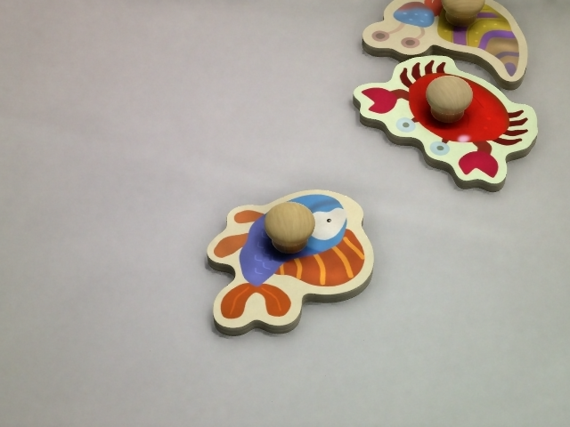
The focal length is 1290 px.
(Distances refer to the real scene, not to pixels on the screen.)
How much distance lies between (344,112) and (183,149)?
5.0 centimetres

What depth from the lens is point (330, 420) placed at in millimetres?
318

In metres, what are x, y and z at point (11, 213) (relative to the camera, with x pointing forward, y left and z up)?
(0.363, 0.077, 0.000)

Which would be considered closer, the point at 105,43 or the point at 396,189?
the point at 396,189

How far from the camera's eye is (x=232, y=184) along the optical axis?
36.9 centimetres

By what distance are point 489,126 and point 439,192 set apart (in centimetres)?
2.8

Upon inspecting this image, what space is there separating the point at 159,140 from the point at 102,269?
0.163 ft

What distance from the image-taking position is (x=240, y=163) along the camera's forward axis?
37.4cm

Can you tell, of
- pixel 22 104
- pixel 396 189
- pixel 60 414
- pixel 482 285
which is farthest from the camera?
pixel 22 104

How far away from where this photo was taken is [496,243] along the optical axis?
354 mm

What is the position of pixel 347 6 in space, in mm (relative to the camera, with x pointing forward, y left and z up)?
(419, -20, 67)

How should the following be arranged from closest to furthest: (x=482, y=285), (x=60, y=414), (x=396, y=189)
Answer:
1. (x=60, y=414)
2. (x=482, y=285)
3. (x=396, y=189)

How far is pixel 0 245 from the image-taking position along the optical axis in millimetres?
355

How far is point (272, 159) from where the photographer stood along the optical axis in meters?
0.375

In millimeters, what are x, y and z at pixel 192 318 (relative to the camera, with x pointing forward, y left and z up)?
(339, 24, -27)

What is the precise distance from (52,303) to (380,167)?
10.1 cm

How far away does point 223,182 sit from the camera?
0.370 m

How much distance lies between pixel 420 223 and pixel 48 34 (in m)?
0.138

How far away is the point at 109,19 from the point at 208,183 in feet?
0.260

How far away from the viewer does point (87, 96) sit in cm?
39.3

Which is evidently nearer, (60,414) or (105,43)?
(60,414)

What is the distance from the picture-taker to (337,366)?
0.328 meters
